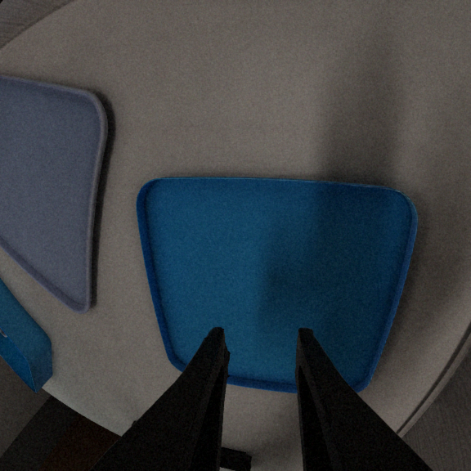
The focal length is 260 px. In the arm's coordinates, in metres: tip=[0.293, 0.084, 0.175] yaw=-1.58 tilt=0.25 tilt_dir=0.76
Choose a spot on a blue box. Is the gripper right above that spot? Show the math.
Blue box: at (7, 311)
Spot straight below the gripper: (283, 253)
Offset right in the image: about -0.410 m
Offset up in the image: about -0.135 m
Image right, in the arm's axes = (cos(yaw), sin(yaw)) = (cos(-1.58), sin(-1.58)) = (-0.009, -1.000)
Image up, in the arm's axes = (-sin(yaw), cos(yaw)) = (1.000, -0.009)
Move = offset right * image right + offset up * image up = -0.410 * (-0.009, -1.000) + (-0.135) * (1.000, -0.009) = (-0.131, 0.411) m
Goal = tip + move = (0.293, 0.084) + (-0.131, 0.411) = (0.162, 0.495) m
Length of the move = sqrt((-0.131)^2 + 0.411^2) = 0.431 m
Lined up (within 0.02 m)? 0.431 >= 0.02, so no
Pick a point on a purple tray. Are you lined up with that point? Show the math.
Purple tray: at (37, 145)
Spot straight below the gripper: (283, 253)
Offset right in the image: about -0.237 m
Offset up in the image: about 0.087 m
Image right, in the arm's axes = (cos(yaw), sin(yaw)) = (cos(-1.58), sin(-1.58)) = (-0.009, -1.000)
Image up, in the arm's axes = (-sin(yaw), cos(yaw)) = (1.000, -0.009)
Move = offset right * image right + offset up * image up = -0.237 * (-0.009, -1.000) + 0.087 * (1.000, -0.009) = (0.089, 0.236) m
Goal = tip + move = (0.293, 0.084) + (0.089, 0.236) = (0.382, 0.320) m
Length of the move = sqrt(0.089^2 + 0.236^2) = 0.252 m
Lined up (within 0.02 m)? 0.252 >= 0.02, so no
